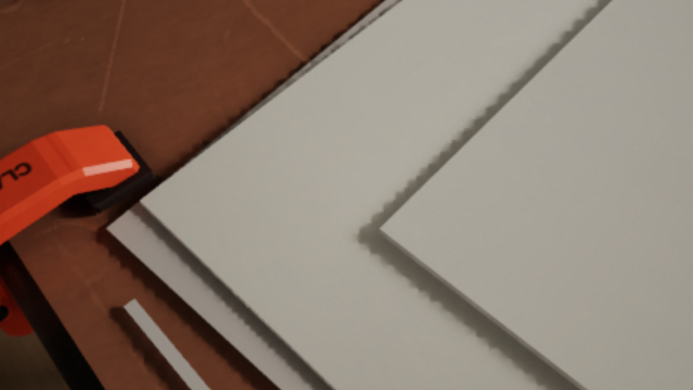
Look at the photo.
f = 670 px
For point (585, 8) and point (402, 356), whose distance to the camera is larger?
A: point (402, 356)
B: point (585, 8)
B
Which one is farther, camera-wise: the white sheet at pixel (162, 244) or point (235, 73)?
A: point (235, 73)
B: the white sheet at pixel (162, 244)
A
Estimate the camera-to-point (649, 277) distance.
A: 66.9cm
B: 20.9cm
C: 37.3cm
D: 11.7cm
B
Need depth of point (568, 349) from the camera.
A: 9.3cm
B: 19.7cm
B
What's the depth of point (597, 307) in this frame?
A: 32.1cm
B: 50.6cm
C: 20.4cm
C
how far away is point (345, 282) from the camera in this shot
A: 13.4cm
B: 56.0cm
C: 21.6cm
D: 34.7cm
C
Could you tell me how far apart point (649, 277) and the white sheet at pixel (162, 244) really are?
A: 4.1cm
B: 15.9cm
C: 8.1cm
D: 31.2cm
B
